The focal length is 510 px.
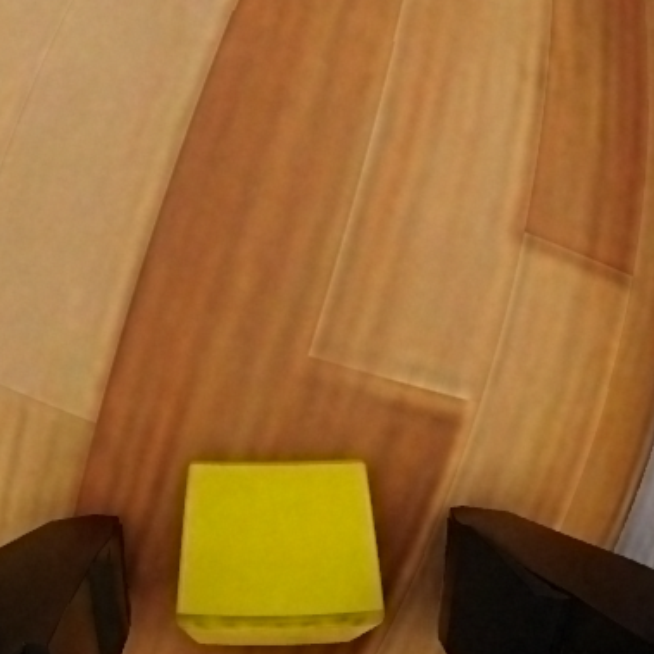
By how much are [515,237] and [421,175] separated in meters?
0.020

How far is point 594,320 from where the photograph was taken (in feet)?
0.289

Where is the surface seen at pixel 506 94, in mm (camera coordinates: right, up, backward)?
(35, 42, -84)

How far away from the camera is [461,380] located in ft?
0.278

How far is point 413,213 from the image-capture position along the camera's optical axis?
8.2cm

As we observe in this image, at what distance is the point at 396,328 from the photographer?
83 millimetres

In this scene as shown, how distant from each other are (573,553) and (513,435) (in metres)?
0.031

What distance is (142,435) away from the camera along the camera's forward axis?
7.8 cm

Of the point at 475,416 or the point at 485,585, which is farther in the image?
the point at 475,416

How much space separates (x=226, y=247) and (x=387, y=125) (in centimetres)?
3.4

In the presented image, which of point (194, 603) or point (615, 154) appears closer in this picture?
point (194, 603)

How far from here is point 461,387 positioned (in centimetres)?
8.5

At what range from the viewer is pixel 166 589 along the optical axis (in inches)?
3.13

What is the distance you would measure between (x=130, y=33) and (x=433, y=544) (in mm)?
107

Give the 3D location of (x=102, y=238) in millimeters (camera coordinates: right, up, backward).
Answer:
(-36, 14, -75)

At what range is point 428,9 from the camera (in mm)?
81
